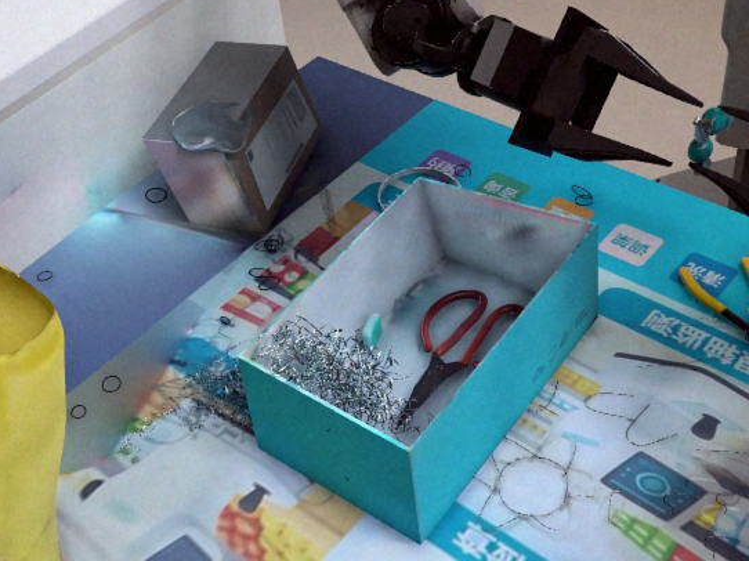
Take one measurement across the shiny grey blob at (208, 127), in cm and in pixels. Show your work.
Physical size ≈ 7.5 cm
Edge pixels: (171, 127), (250, 127)
Apparent size = 250 − 171 = 79 px
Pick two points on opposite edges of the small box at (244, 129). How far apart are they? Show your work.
Physical size ≈ 19.8 cm
Edge pixels: (183, 210), (295, 64)
Apparent size = √((295 − 183)² + (210 − 64)²) = 184 px
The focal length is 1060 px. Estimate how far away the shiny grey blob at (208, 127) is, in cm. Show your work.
Distance from the camera = focal length × physical size ÷ apparent size = 1060 × 7.5 ÷ 79 = 100.6 cm
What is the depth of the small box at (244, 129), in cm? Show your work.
Distance from the camera = focal length × physical size ÷ apparent size = 1060 × 19.8 ÷ 184 = 114.1 cm
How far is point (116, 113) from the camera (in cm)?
110.2
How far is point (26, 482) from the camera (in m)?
0.745
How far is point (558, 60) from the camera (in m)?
0.731
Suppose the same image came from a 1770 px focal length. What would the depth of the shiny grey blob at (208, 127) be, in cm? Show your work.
Distance from the camera = focal length × physical size ÷ apparent size = 1770 × 7.5 ÷ 79 = 168.0 cm
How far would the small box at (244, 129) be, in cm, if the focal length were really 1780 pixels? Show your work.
Distance from the camera = focal length × physical size ÷ apparent size = 1780 × 19.8 ÷ 184 = 191.5 cm
